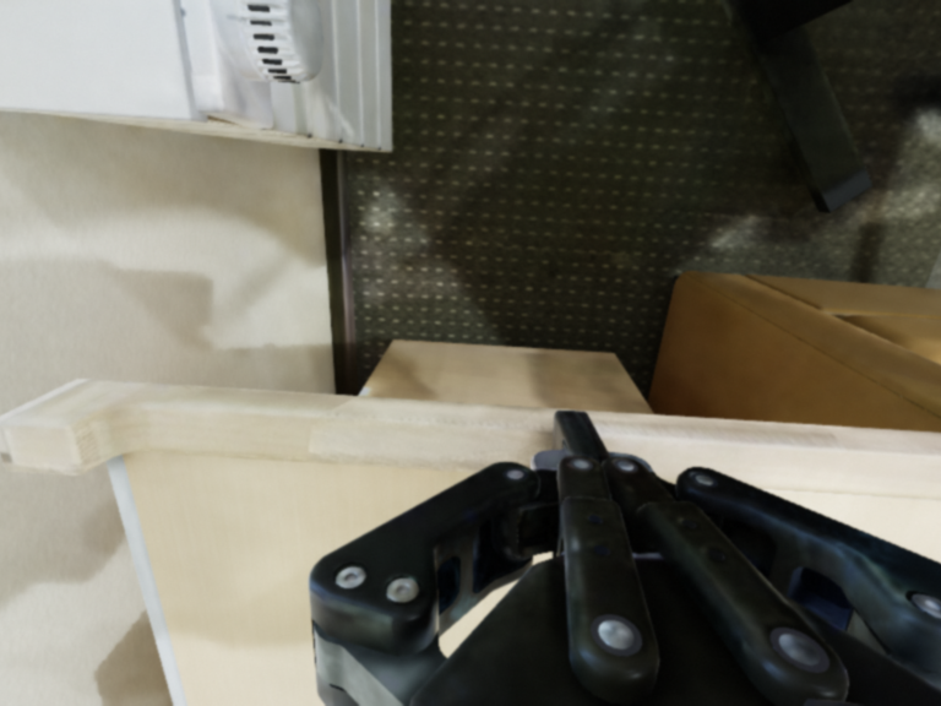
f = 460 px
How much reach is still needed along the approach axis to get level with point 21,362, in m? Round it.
Depth-wise, along the approach, point 21,362 lies in front of the fingers by 0.10 m.

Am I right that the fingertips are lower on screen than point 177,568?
No.

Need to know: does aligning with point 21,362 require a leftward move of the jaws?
yes

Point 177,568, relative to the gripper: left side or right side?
Compared with the jaws, point 177,568 is off to the left.

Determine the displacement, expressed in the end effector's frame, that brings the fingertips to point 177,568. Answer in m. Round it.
Measured from the fingertips in the gripper frame, point 177,568 lies 0.16 m left, 0.07 m down and 0.01 m forward.

